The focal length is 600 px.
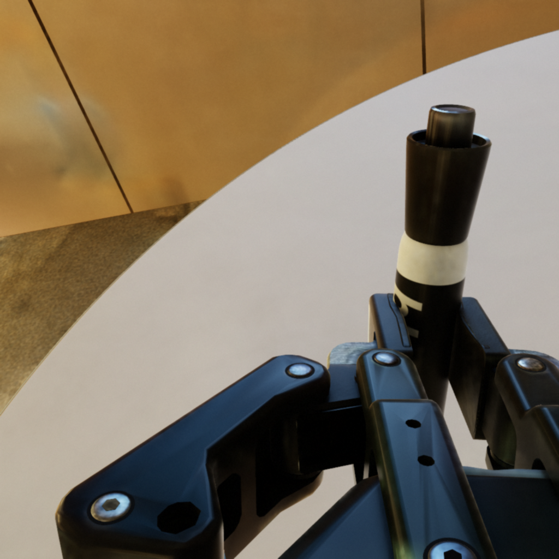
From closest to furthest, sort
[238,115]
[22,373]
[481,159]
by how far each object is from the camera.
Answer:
[481,159], [22,373], [238,115]

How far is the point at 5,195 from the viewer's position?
1.782 meters

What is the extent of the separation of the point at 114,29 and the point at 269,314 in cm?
122.9

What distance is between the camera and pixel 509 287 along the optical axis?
437 mm

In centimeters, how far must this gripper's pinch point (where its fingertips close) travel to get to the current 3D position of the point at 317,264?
32.8

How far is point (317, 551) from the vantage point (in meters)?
0.078

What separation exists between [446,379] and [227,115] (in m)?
1.541

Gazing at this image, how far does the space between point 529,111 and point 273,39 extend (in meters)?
1.022

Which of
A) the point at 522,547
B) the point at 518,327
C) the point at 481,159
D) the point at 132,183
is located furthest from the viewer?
the point at 132,183

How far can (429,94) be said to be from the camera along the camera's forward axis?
0.639 metres

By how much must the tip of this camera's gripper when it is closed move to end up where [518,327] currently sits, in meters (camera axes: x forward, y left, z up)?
(0.244, -0.125, -0.019)

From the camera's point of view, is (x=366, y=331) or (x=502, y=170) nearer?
(x=366, y=331)

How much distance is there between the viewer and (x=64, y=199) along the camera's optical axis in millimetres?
1799

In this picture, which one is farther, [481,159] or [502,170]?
[502,170]

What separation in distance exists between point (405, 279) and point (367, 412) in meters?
0.051

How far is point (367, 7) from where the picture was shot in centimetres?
142.7

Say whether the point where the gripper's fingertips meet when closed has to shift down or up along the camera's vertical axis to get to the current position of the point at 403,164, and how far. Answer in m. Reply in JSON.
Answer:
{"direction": "up", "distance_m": 0.123}

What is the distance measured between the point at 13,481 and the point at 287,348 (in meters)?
0.209

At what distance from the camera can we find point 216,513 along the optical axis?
0.270ft

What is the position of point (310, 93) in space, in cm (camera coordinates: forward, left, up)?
(157.8, -8.1, 49.2)

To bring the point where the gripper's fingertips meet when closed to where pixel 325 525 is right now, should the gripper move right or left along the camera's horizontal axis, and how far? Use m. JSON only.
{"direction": "left", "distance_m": 0.033}

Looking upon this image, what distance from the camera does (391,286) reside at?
0.460 metres

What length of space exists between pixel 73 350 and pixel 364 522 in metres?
0.436

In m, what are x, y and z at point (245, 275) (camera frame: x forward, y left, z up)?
(0.501, 0.028, 0.003)

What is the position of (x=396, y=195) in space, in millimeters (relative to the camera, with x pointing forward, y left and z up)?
(534, -104, 75)

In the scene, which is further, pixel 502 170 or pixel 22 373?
pixel 22 373

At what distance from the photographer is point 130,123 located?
1.625m
